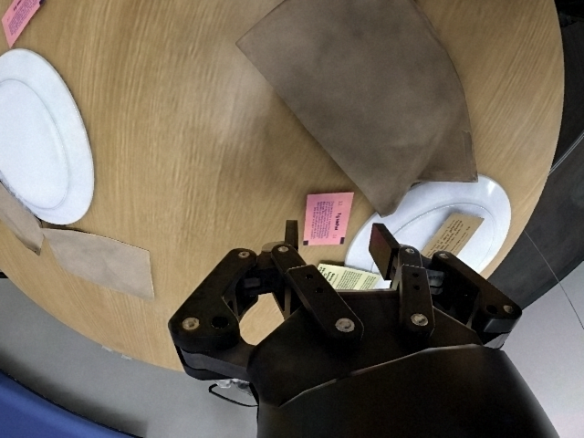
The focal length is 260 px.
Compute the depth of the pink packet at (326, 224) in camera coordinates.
20.0cm
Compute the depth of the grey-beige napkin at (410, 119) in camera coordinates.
14.2cm
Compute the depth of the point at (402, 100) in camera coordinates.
13.5cm
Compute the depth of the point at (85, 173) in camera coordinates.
16.4cm
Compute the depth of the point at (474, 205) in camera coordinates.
18.1cm
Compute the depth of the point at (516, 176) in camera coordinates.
17.0cm
